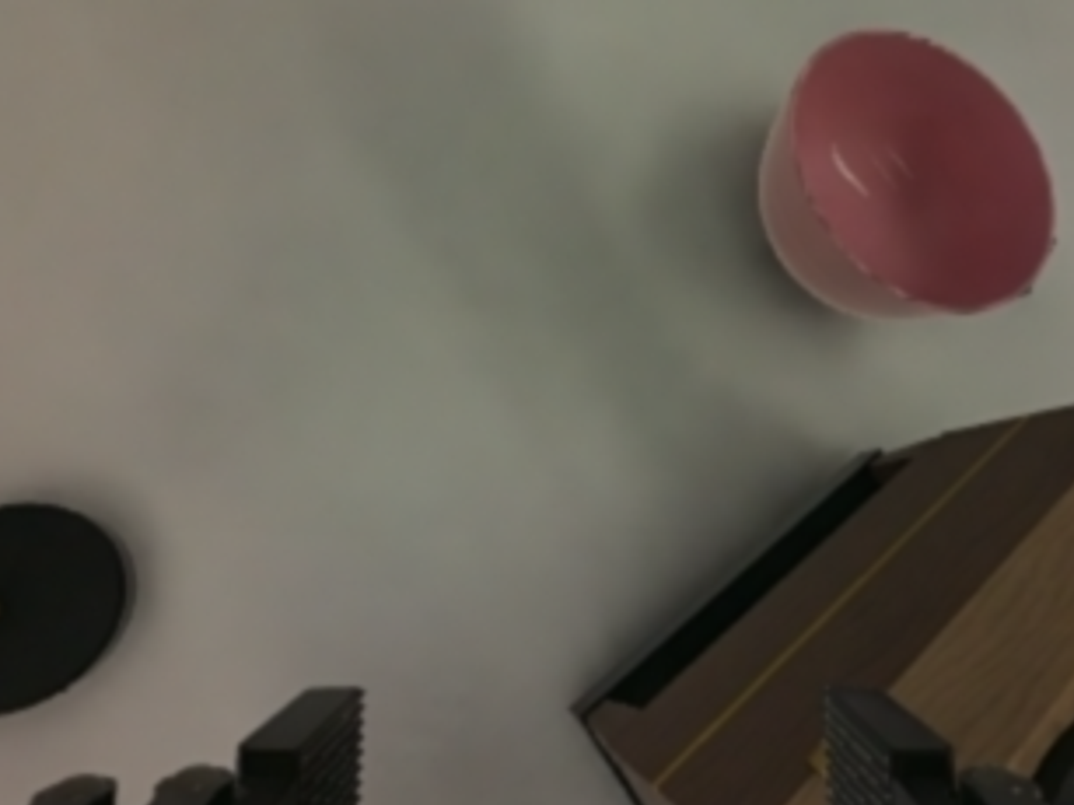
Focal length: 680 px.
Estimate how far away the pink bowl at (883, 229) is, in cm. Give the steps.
Real size ≈ 14.9 cm
Opposite edges: (760, 175), (1048, 175)
Apparent size = 1048 - 760 = 288 px
Depth = focal length × real size / apparent size = 680 × 14.9 / 288 = 35.2 cm
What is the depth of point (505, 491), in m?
0.304
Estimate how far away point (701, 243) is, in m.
0.369
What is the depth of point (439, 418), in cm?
30.5
